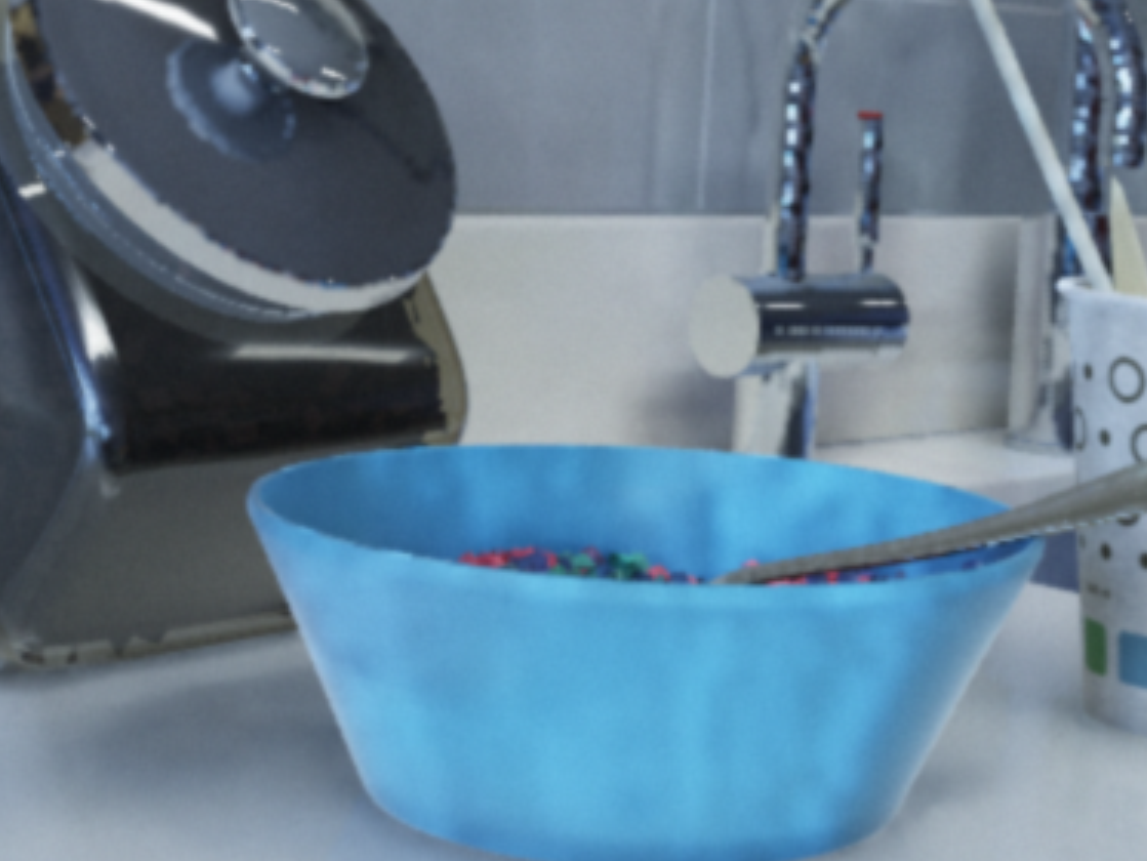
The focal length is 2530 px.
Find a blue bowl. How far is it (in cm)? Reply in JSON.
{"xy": [438, 730], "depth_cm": 50.8}
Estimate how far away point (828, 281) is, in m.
1.022
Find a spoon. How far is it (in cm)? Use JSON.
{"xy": [1127, 499], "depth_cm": 54.1}
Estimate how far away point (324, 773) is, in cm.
57.3
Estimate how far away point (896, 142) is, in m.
1.165
